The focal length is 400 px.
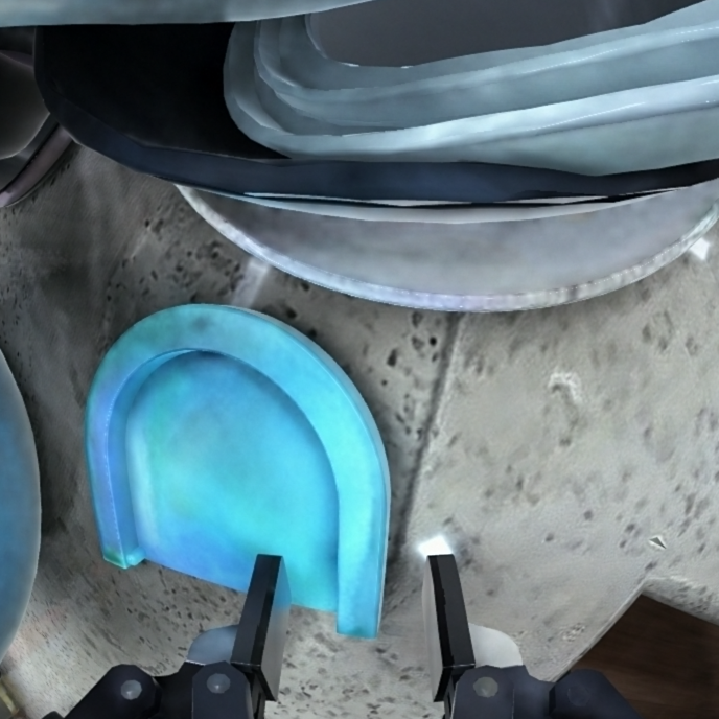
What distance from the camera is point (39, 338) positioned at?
0.142 meters

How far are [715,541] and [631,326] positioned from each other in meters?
0.093

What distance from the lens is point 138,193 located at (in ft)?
0.414

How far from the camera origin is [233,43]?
0.251 feet

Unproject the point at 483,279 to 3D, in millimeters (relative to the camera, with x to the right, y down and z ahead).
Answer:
(26, -17, 81)

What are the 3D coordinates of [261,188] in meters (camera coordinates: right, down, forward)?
(-0.010, -0.018, 0.038)

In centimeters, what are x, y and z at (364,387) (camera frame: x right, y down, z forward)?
(0.1, 0.8, 11.6)

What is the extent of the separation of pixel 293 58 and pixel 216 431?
4.24 inches

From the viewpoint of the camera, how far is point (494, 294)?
2.93 inches

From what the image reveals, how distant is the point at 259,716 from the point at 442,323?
11.2cm

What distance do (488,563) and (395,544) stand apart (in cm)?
3.1

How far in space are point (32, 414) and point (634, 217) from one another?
0.242 metres

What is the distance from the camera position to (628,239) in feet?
0.248

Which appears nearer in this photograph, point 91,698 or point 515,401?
point 91,698

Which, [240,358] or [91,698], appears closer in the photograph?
[91,698]

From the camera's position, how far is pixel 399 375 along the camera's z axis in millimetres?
114

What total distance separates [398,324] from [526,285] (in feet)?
0.143

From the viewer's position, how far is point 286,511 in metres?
0.121

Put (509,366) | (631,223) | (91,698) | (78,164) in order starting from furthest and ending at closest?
(78,164) > (509,366) > (631,223) > (91,698)

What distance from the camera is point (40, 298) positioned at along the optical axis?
5.54 inches

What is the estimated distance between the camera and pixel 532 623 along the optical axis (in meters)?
0.113

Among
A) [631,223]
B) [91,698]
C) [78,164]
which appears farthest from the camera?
[78,164]

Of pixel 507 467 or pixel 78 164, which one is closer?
pixel 507 467
